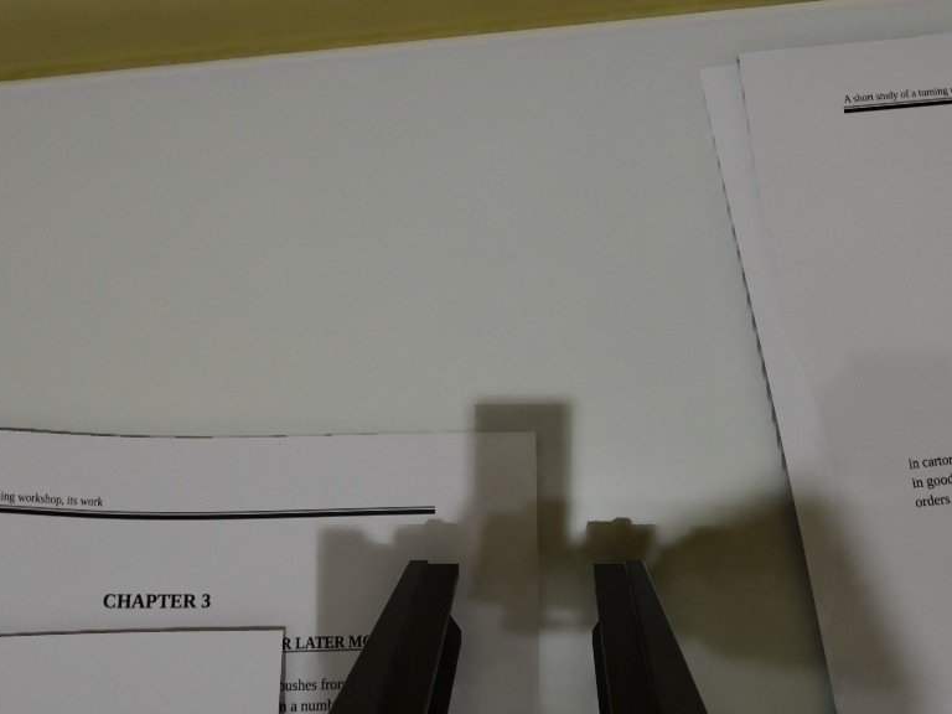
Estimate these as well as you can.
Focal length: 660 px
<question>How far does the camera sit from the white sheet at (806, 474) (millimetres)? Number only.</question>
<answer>185</answer>
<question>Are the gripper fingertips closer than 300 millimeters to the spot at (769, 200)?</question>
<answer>yes</answer>
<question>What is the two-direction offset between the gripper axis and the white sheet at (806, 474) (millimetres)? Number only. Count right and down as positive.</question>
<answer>[78, -21]</answer>
